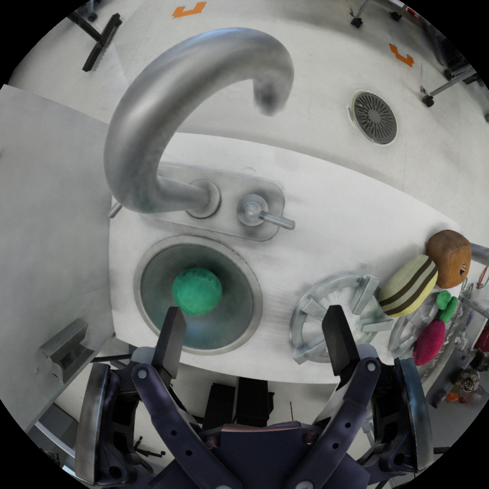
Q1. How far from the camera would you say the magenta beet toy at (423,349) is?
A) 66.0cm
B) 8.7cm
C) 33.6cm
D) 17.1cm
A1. D

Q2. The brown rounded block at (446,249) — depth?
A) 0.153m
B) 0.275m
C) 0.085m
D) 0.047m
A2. A

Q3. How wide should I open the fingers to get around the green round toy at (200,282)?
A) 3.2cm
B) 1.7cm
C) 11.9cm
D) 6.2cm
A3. D

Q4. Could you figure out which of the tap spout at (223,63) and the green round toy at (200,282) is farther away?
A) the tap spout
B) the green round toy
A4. B

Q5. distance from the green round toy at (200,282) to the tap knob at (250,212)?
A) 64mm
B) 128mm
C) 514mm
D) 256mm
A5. B

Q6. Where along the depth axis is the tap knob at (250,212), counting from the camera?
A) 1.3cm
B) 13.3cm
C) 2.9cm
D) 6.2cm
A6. B

